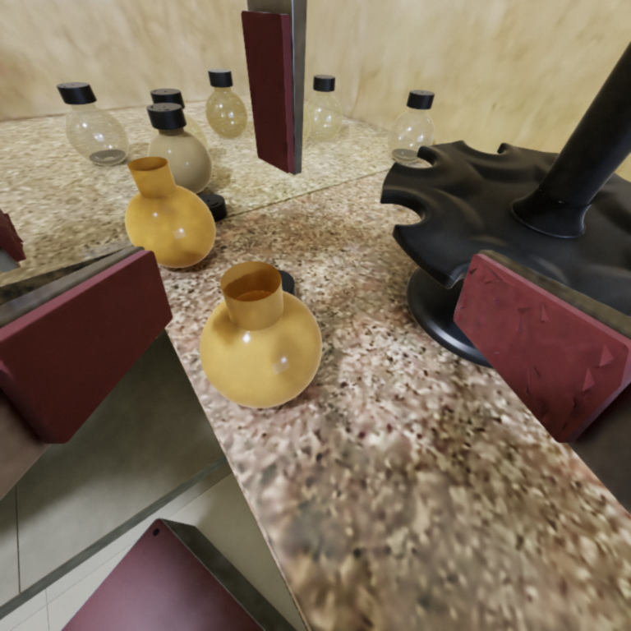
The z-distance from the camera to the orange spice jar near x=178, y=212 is 9.7 in.
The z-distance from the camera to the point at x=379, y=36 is 22.2 in.
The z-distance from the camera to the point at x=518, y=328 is 2.2 in.
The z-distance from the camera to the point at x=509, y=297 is 2.4 in.
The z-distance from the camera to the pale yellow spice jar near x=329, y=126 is 21.1 in.
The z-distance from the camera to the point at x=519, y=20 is 15.6 in.
